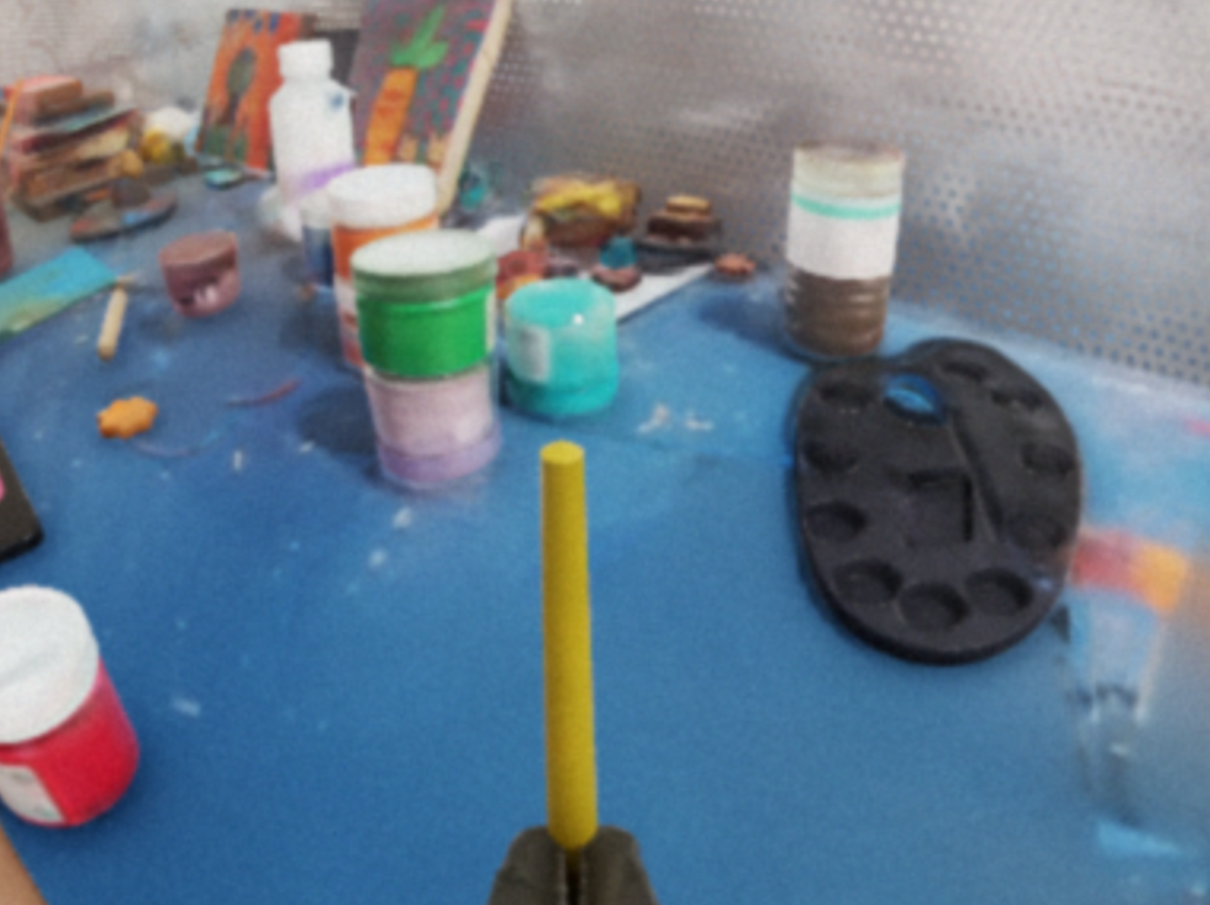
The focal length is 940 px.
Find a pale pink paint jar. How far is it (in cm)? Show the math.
Pixel: (458, 414)
Endpoints: (375, 426), (498, 410)
Size in pixels = √((498 - 375)² + (426 - 410)²) = 124 px
Physical size ≈ 5.8 cm
Distance from the camera = focal length × physical size / size in pixels = 940 × 5.8 / 124 = 44.0 cm
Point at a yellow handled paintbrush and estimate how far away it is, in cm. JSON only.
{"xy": [560, 519], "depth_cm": 6.8}
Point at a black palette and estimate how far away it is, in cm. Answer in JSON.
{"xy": [925, 547], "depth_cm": 35.9}
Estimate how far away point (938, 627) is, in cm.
32.6
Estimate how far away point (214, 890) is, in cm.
23.2
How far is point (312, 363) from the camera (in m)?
0.54
